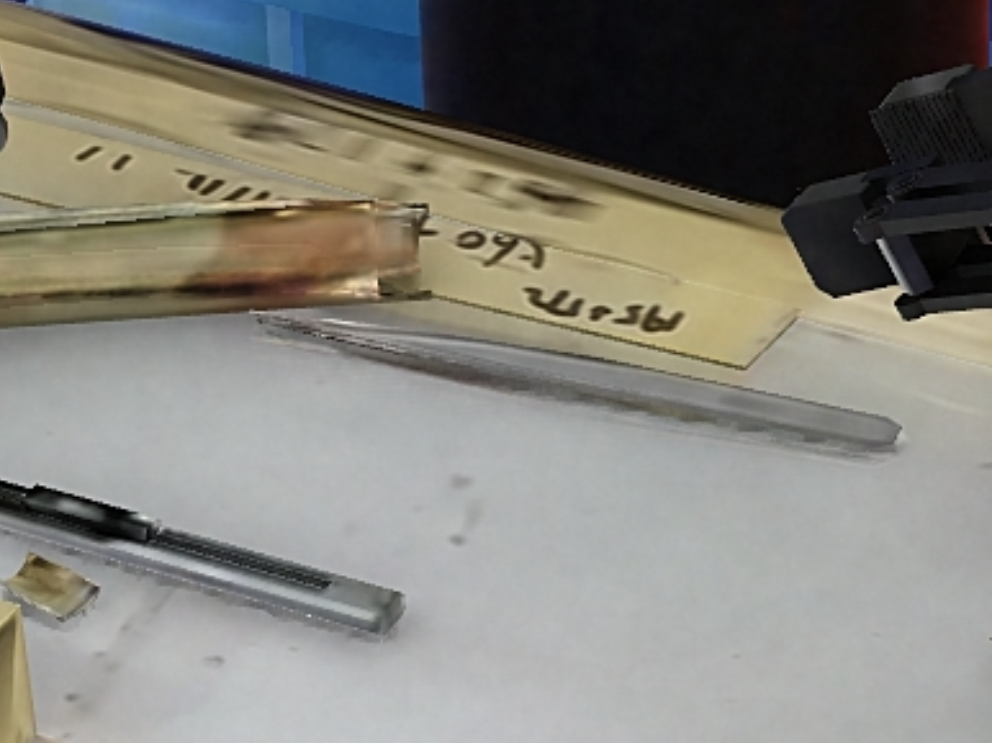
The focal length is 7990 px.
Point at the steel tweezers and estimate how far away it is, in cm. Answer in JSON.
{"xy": [515, 361], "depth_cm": 152.6}
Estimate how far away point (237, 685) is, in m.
1.451
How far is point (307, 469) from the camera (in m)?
1.508
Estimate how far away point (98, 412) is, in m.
1.529
